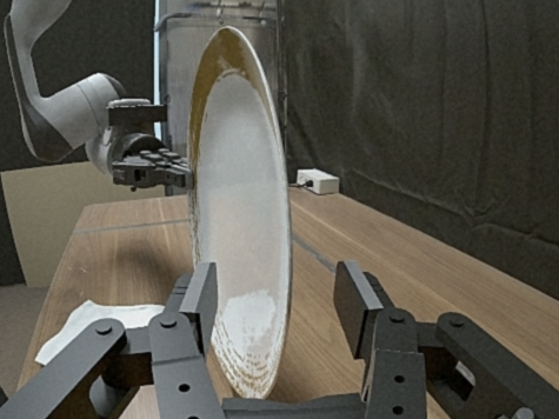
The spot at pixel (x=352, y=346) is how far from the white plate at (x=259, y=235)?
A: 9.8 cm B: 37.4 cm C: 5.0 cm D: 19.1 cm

A

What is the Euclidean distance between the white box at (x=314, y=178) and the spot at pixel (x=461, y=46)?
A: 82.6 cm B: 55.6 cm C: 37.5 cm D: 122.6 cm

B

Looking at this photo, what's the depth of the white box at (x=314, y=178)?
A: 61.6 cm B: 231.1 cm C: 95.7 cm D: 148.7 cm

C

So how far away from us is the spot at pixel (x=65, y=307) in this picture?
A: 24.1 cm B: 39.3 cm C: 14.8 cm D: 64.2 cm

B

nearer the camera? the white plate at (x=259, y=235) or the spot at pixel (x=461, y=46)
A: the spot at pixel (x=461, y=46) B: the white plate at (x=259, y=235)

B

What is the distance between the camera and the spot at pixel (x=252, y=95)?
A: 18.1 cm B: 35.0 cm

A

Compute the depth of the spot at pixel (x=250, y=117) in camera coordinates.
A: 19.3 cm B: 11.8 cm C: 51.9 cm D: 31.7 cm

A

